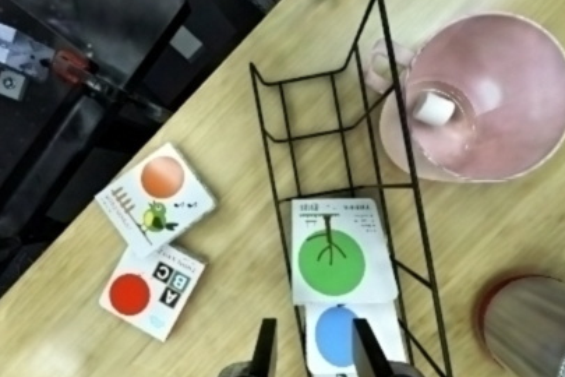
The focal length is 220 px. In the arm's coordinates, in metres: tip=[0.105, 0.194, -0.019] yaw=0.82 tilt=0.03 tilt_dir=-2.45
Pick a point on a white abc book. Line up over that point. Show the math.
White abc book: pixel (156, 288)
Where the gripper would land: (312, 276)
Error right in the image: about -0.176 m
Error up in the image: about -0.036 m
Image right, in the arm's axes = (cos(yaw), sin(yaw)) = (cos(0.82), sin(0.82)) = (0.682, 0.731)
Image up, in the arm's axes = (-sin(yaw), cos(yaw)) = (-0.731, 0.682)
Move = error right * image right + error up * image up = -0.176 * (0.682, 0.731) + (-0.036) * (-0.731, 0.682) = (-0.094, -0.153) m
New position = tip + move = (0.105, 0.194) + (-0.094, -0.153) = (0.011, 0.041) m
Length of the move = sqrt((-0.094)^2 + (-0.153)^2) = 0.180 m
Already lined up (within 0.02 m)? 0.180 >= 0.02, so no
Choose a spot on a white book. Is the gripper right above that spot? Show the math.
White book: pixel (339, 272)
Where the gripper would land: (312, 276)
Error right in the image: about 0.024 m
Error up in the image: about 0.002 m
Image right, in the arm's axes = (cos(yaw), sin(yaw)) = (cos(0.82), sin(0.82)) = (0.682, 0.731)
Image up, in the arm's axes = (-sin(yaw), cos(yaw)) = (-0.731, 0.682)
Move = error right * image right + error up * image up = 0.024 * (0.682, 0.731) + 0.002 * (-0.731, 0.682) = (0.015, 0.019) m
New position = tip + move = (0.105, 0.194) + (0.015, 0.019) = (0.120, 0.213) m
Length of the move = sqrt(0.015^2 + 0.019^2) = 0.024 m
Lined up (within 0.02 m)? 0.024 >= 0.02, so no
